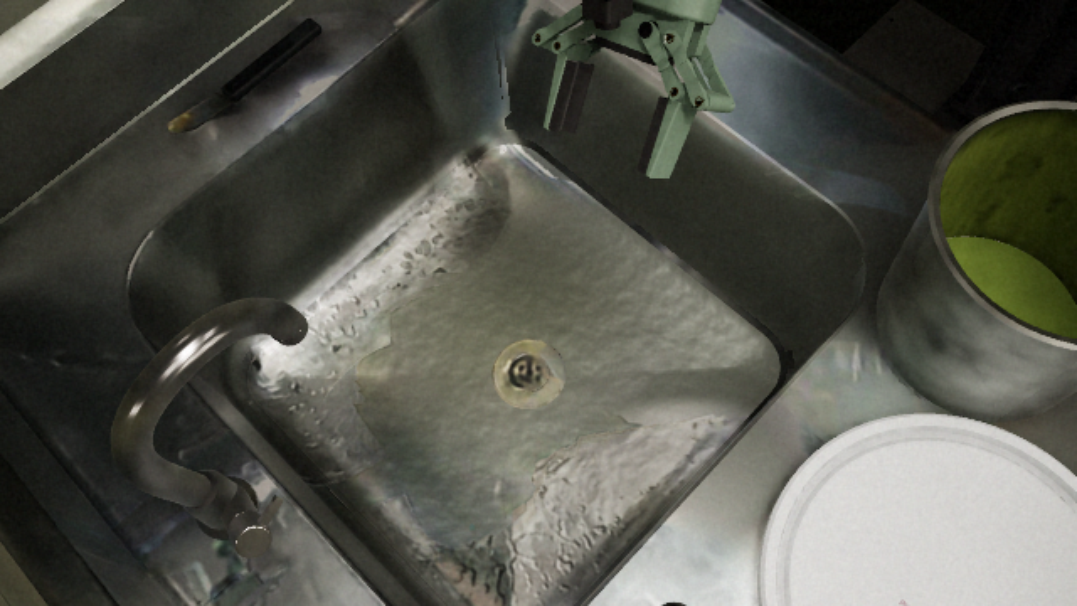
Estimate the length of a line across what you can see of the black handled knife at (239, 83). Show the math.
Physical span ≈ 18.0 cm
Endpoints: (173, 134), (319, 24)
Span in the image = √((319 − 173)² + (134 − 24)²) = 183 px
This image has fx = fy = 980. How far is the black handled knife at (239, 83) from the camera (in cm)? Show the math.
Distance = focal length × physical span ÷ span in the image = 980 × 18.0 ÷ 183 = 96.4 cm
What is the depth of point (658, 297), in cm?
113.2
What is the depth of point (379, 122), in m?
1.047
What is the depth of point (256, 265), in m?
1.046
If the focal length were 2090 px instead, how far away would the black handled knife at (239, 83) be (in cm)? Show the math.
Distance = focal length × physical span ÷ span in the image = 2090 × 18.0 ÷ 183 = 205.6 cm
